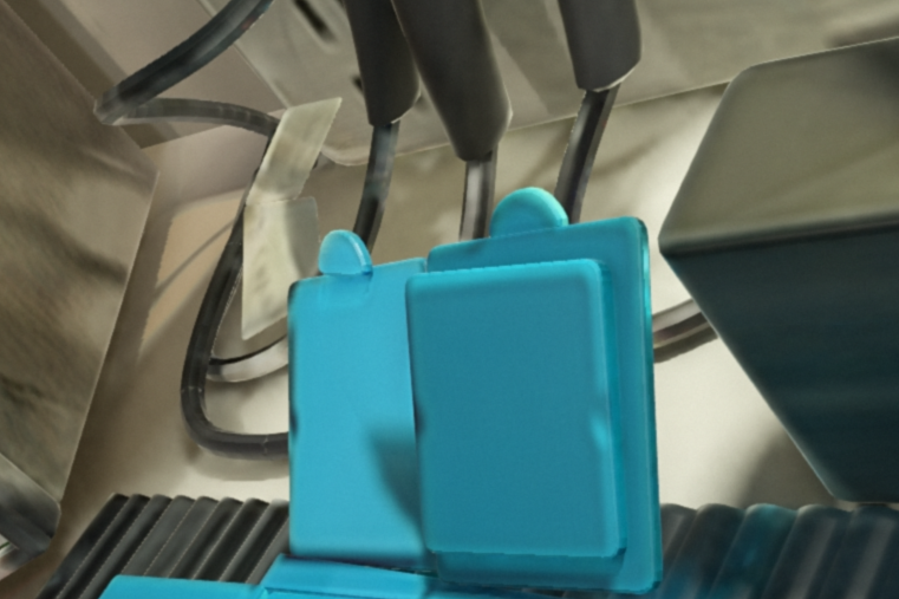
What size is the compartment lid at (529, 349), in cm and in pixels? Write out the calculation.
Real size ≈ 5.6 cm
Edge pixels: (523, 189), (540, 589)
Size in pixels = √((540 − 523)² + (589 − 189)²) = 400 px
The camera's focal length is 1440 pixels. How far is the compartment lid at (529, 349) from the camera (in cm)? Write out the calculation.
Depth = focal length × real size / size in pixels = 1440 × 5.6 / 400 = 20.2 cm
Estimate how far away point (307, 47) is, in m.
0.357
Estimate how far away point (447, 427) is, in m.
0.208
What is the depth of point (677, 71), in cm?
30.9
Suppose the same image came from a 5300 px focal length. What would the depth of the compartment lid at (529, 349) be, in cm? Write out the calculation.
Depth = focal length × real size / size in pixels = 5300 × 5.6 / 400 = 74.2 cm
